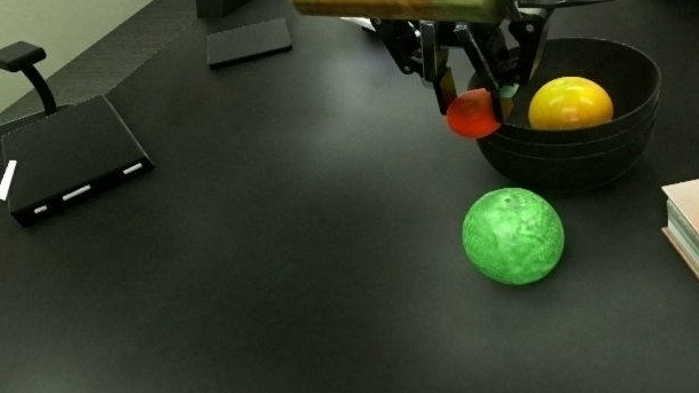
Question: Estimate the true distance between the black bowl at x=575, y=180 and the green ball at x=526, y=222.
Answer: 9.9 centimeters.

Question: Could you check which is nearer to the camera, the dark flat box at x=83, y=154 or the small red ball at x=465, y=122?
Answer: The small red ball.

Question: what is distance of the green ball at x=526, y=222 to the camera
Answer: 49.2 centimeters.

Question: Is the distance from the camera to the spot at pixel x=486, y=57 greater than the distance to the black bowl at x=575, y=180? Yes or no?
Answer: No.

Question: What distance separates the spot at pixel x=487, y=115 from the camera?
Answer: 50.3 centimeters.

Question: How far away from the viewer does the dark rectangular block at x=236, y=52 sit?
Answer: 101.6 centimeters.

